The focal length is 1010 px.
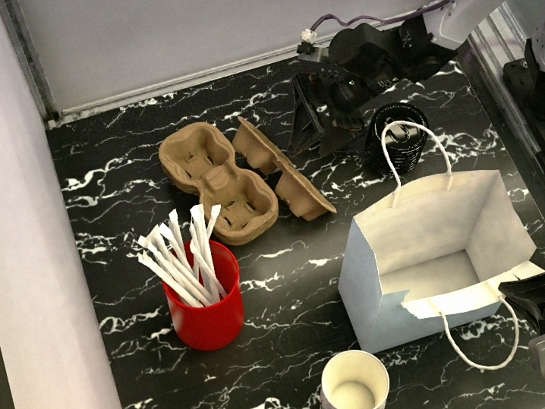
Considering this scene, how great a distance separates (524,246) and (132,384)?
59.1 centimetres

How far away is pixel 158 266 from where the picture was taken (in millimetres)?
1359

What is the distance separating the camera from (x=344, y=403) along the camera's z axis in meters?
1.37

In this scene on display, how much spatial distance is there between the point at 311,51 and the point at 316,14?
233 mm

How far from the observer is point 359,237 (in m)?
1.29

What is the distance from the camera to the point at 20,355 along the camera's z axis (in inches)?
22.28

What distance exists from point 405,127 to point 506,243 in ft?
0.99

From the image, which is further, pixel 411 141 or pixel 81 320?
pixel 411 141

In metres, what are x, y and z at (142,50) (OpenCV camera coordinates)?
(-0.219, -0.259, 1.693)

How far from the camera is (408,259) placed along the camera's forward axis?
4.978 feet

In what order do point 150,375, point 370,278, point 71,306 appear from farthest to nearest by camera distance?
point 150,375 > point 370,278 > point 71,306

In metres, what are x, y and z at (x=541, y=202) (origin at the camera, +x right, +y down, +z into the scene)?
(0.431, -0.004, 1.611)

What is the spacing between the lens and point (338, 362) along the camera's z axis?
1.33m

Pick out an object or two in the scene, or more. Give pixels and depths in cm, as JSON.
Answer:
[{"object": "light blue paper bag", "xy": [435, 222], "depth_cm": 143.3}, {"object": "brown pulp cup carrier", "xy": [262, 146], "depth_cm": 156.3}, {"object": "paper cup", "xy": [345, 389], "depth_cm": 138.1}, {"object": "wrapped straw", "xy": [163, 227], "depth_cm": 134.6}]

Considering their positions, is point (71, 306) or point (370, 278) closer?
point (71, 306)

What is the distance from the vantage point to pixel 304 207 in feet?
5.01

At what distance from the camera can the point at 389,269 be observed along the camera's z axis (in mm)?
1525

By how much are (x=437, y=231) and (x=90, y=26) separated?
634 millimetres
